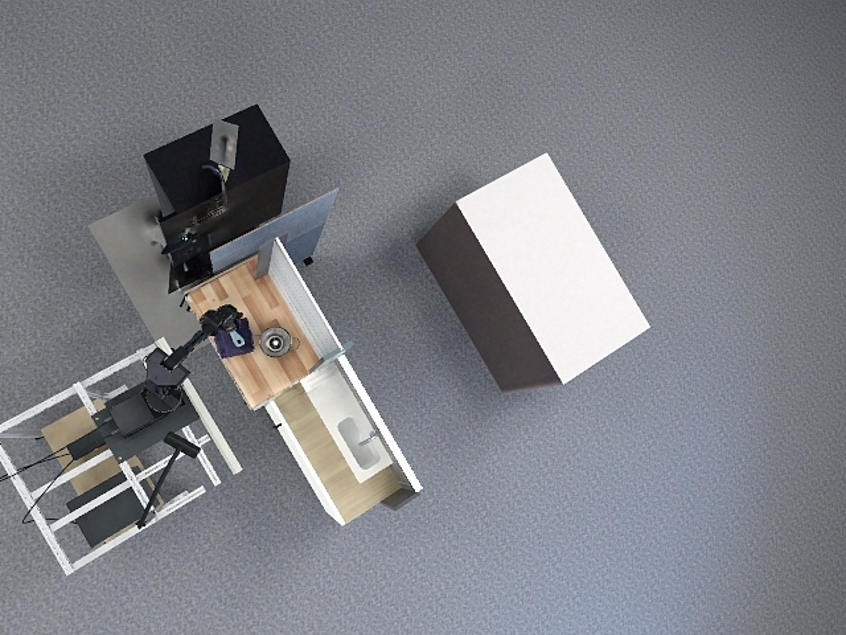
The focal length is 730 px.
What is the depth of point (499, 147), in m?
3.215
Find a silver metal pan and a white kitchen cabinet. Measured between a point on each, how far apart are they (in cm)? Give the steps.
Silver metal pan: at (278, 332), depth ≈ 225.5 cm
White kitchen cabinet: at (308, 467), depth ≈ 233.4 cm
Gap across the image ≈ 44.1 cm
Depth gap = 233.4 - 225.5 = 7.9 cm
Total distance = √(gap across the image² + depth gap²) = √(44.1² + 7.9²) = 44.8 cm
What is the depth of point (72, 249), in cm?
272.3
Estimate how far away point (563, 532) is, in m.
3.010
